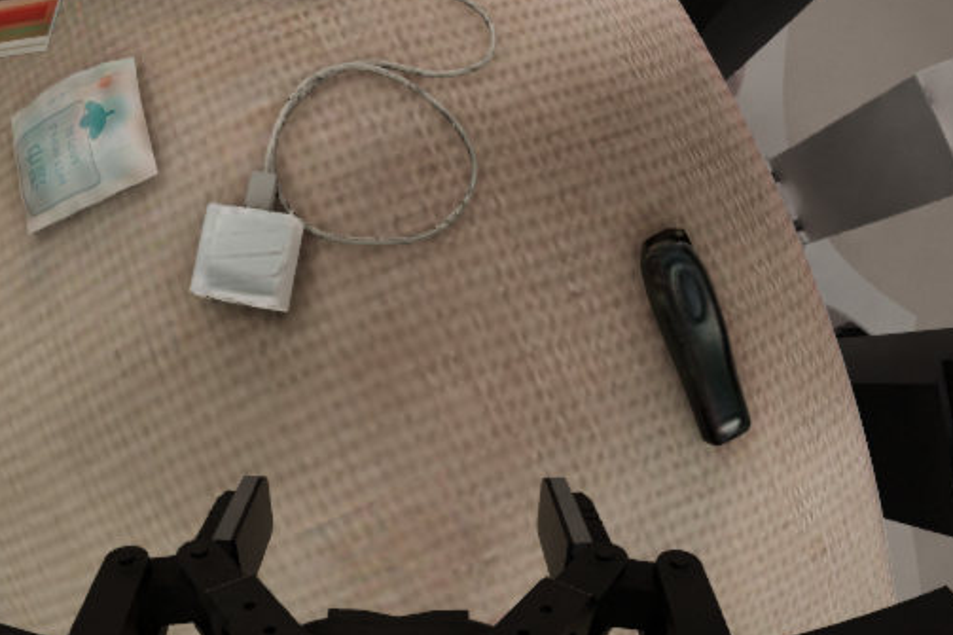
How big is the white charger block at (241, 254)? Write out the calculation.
True span ≈ 5.4 cm
Endpoints: (199, 247), (297, 265)
Apparent span = √((297 - 199)² + (265 - 247)²) = 100 px
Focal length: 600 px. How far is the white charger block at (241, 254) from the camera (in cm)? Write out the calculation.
Distance = focal length × true span / apparent span = 600 × 5.4 / 100 = 32.4 cm
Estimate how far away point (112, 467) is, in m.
0.32
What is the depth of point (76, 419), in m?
0.32
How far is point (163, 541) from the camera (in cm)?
31.2
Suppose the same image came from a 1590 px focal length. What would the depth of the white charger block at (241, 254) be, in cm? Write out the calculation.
Distance = focal length × true span / apparent span = 1590 × 5.4 / 100 = 85.9 cm
